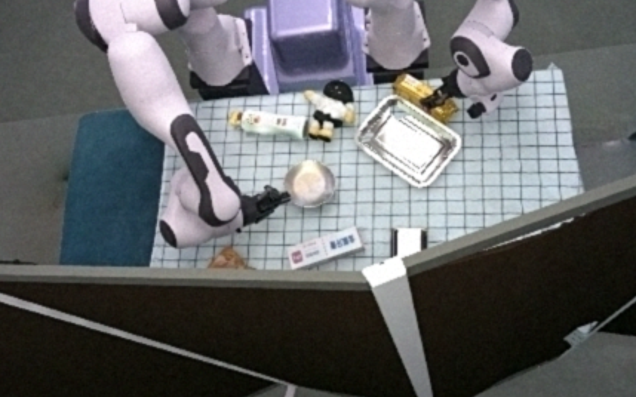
(1) What depth does the camera see the plush toy located at (338, 105) at?
Solution: roughly 1.73 m
(2) Please tell me the depth of the toothpaste box located at (322, 248) as seen from the camera.
Solution: roughly 1.62 m
(3) distance camera the tray located at (441, 142)
Solution: roughly 1.71 m
(4) What's the camera depth reading for the round plate located at (313, 190)?
Solution: roughly 1.68 m
(5) farther from camera: the folding screen located at (126, 348) or the spot at (549, 77)?
Solution: the spot at (549, 77)
(6) How far does the camera sit from the spot at (123, 377)?
Solution: roughly 1.42 m
(7) Find which of the bottle located at (285, 129) and the spot at (236, 222) lies farther from the camera.
Solution: the bottle located at (285, 129)
